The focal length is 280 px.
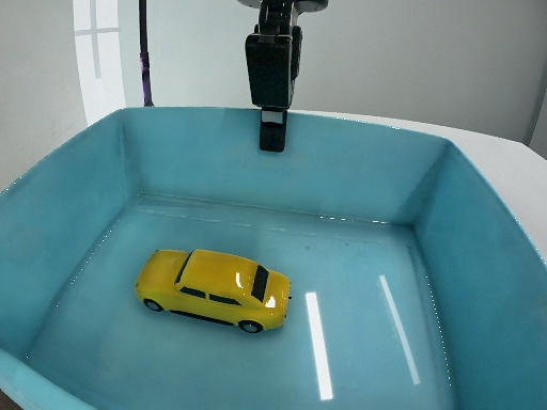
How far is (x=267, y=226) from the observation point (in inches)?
9.94

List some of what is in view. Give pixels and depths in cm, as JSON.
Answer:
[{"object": "yellow toy car", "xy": [170, 276], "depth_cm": 16.9}]

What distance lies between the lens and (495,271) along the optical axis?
0.13 metres

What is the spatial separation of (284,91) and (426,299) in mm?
192

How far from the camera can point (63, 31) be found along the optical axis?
2.983ft

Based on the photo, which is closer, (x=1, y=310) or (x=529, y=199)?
(x=1, y=310)

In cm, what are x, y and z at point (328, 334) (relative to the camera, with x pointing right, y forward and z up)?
(3.7, 16.7, -8.6)

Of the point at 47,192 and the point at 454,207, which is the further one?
the point at 454,207

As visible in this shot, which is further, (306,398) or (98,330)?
(98,330)

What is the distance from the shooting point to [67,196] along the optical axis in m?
0.18

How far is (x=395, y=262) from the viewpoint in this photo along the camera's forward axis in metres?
0.22

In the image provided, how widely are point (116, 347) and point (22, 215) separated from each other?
0.11 metres

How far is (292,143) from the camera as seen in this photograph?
235 mm

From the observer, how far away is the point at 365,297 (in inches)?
7.57

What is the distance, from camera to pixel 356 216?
0.27 meters

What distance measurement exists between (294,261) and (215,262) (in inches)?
2.94

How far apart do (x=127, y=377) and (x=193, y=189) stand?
190 mm

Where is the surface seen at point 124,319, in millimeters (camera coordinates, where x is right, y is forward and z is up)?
(-105, 164, -81)
